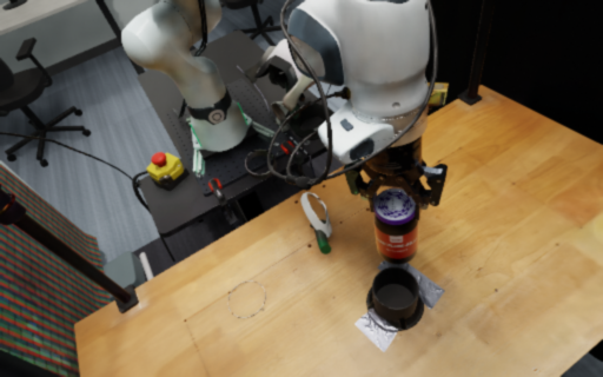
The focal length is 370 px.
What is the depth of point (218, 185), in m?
0.995
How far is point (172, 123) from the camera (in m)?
1.246
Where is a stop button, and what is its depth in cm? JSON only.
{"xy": [165, 176], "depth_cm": 101.9}
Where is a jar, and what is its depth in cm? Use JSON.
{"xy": [401, 239], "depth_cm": 59.0}
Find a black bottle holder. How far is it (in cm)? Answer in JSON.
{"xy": [402, 298], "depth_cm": 70.2}
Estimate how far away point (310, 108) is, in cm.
116.3
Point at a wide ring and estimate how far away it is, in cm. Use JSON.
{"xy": [264, 174], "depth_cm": 98.8}
